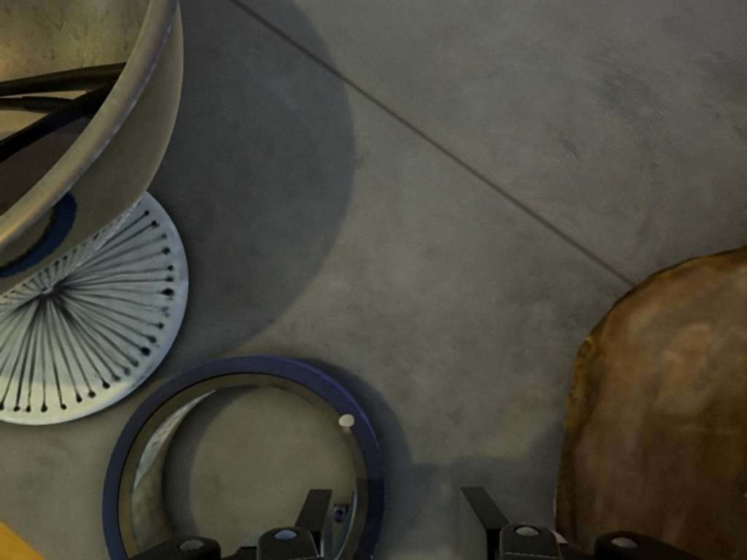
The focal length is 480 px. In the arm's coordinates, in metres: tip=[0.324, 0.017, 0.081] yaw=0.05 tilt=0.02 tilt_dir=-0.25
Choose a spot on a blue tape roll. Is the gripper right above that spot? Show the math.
Blue tape roll: pixel (141, 457)
Going straight down, the gripper lands at: (390, 485)
Offset right in the picture ≈ -0.085 m
Offset up in the picture ≈ 0.015 m
Picture right, in the arm's axes = (cos(yaw), sin(yaw)) = (cos(0.05), sin(0.05)) = (0.999, 0.050)
Picture up, in the arm's axes = (-sin(yaw), cos(yaw)) = (-0.050, 0.999)
Move = offset right × picture right + offset up × picture up = -0.085 × (0.999, 0.050) + 0.015 × (-0.050, 0.999) = (-0.086, 0.011) m
New position = tip + move = (0.324, 0.017) + (-0.086, 0.011) = (0.238, 0.028) m
Length of the move = √((-0.086)² + 0.011²) = 0.087 m
Lined up (within 0.02 m)? 0.087 ≥ 0.02, so no
